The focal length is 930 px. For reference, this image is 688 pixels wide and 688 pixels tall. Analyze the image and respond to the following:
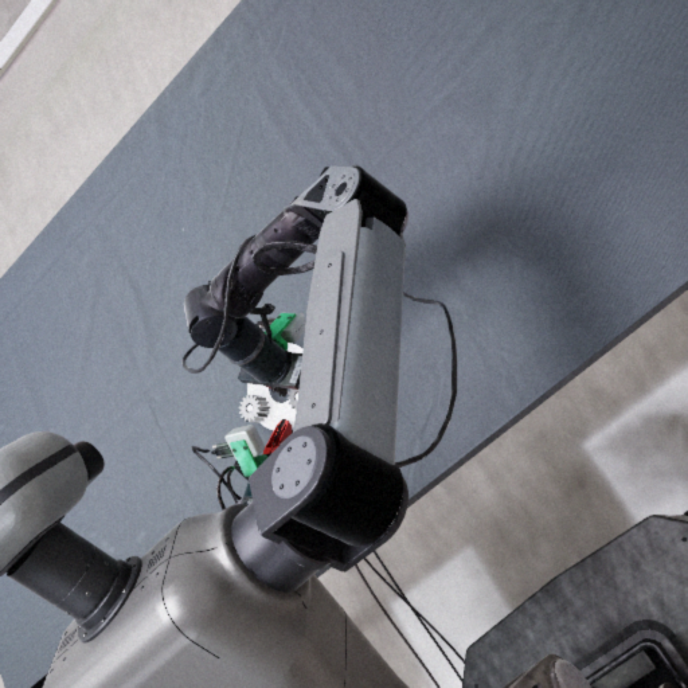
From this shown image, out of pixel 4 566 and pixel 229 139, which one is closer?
pixel 4 566

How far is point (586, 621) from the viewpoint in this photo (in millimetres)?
1710

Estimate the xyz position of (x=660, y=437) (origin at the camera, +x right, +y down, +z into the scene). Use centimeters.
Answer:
(68.1, 20.1, 199.2)

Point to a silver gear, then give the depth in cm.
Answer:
[257,406], 142.2 cm

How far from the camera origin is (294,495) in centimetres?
80.2

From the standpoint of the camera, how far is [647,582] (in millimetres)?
1662

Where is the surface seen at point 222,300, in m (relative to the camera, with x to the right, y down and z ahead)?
(-0.153, -0.055, 1.163)

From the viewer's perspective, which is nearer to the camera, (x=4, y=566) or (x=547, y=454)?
(x=4, y=566)

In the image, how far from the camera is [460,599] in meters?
2.192

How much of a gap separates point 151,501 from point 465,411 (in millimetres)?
599

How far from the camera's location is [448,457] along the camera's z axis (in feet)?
4.168

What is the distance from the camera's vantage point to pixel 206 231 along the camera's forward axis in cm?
157.8

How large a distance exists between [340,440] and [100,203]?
1.089 m

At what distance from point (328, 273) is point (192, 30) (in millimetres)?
2263

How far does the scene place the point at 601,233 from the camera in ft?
3.922

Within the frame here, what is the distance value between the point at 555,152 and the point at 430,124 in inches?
8.09

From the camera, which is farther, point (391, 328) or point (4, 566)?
point (391, 328)

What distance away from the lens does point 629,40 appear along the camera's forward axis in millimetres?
1211
